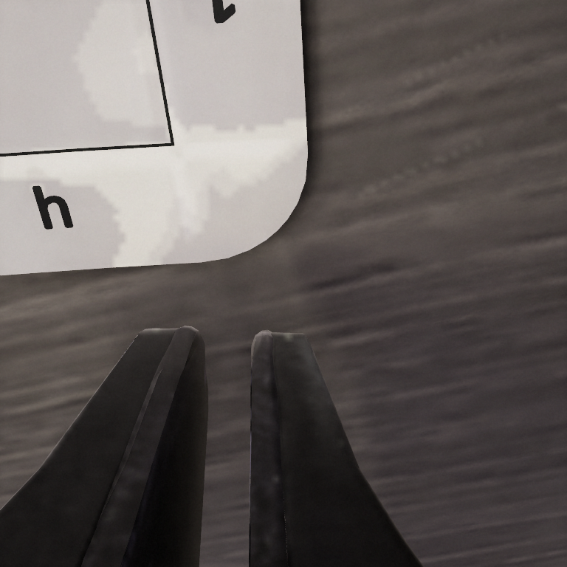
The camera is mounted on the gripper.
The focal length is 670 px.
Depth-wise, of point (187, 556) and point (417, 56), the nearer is point (187, 556).
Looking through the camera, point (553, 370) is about 0.12 metres away.
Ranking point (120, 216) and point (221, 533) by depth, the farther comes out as point (221, 533).
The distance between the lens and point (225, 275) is 0.11 metres.
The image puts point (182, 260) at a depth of 0.10 metres.
